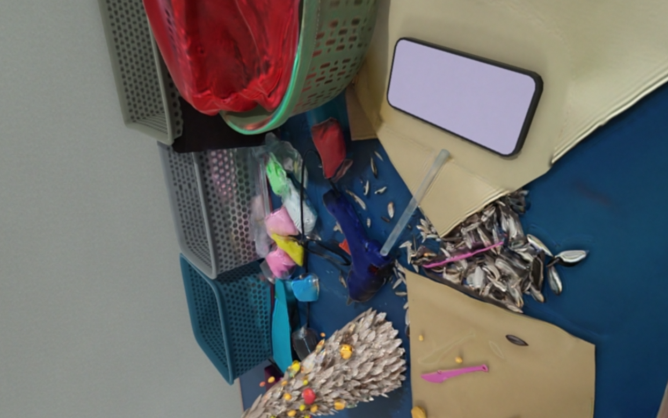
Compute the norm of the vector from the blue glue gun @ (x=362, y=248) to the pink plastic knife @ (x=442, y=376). 16.7 cm
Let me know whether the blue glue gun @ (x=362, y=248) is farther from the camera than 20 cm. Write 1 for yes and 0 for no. 1
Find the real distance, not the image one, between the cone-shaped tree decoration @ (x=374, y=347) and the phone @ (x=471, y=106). 30.9 cm
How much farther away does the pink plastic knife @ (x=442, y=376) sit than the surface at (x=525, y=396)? 8.0 cm
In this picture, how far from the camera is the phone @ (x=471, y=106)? 35.3 cm
